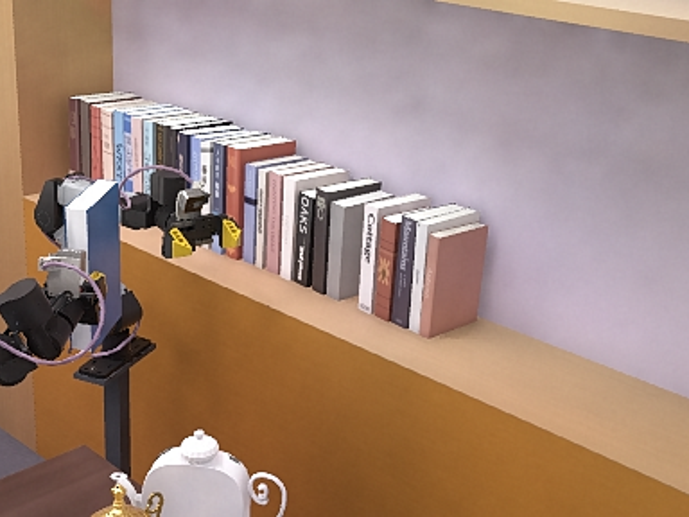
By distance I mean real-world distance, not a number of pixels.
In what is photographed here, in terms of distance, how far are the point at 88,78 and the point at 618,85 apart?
1.527 metres

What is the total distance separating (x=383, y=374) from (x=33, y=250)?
122.6 cm

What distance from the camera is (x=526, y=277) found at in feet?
6.755

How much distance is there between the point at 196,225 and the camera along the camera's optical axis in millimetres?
1993

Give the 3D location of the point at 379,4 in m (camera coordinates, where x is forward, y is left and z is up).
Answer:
(2.143, -0.074, 0.537)

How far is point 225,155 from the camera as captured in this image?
91.42 inches

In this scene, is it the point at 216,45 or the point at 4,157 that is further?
the point at 4,157

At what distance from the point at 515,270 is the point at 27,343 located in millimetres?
981

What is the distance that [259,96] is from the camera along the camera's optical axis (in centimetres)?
245.2

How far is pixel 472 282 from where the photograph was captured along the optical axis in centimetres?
208.6

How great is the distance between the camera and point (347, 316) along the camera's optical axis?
2122 millimetres

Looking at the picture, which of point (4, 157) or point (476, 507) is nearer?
point (476, 507)

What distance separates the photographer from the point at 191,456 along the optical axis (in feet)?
4.689

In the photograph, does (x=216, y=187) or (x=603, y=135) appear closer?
(x=603, y=135)

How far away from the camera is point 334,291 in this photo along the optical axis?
2194 millimetres

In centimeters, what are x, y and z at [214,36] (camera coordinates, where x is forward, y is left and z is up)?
(250.9, 32.2, 54.9)

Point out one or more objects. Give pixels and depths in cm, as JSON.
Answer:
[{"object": "book", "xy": [76, 160], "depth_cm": 271.7}]

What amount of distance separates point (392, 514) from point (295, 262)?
23.13 inches
